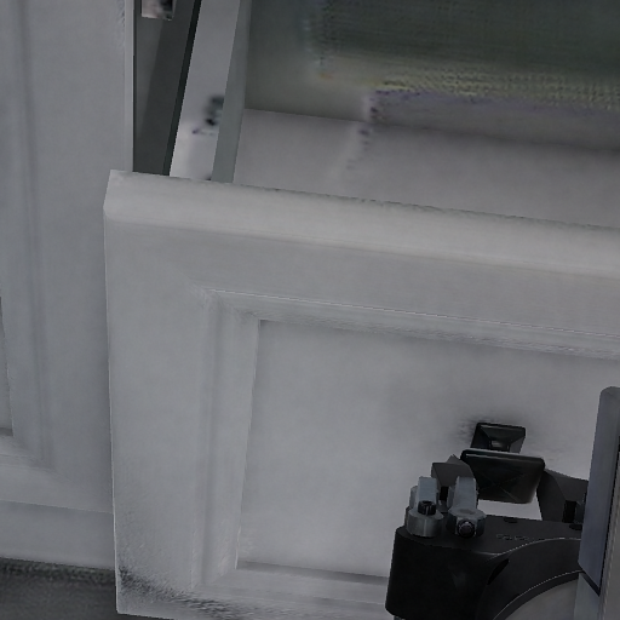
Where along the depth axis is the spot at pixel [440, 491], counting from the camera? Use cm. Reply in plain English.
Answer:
54.0 centimeters, roughly.
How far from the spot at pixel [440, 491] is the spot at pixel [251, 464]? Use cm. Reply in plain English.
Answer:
About 11.6 centimeters.
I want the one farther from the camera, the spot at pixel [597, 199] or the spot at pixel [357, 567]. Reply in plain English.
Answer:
The spot at pixel [597, 199] is deeper.
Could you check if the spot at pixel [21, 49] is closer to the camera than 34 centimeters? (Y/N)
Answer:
N
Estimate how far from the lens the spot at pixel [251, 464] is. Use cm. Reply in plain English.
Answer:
63.7 centimeters or so.
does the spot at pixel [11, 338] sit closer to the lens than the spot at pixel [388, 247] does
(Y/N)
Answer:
N
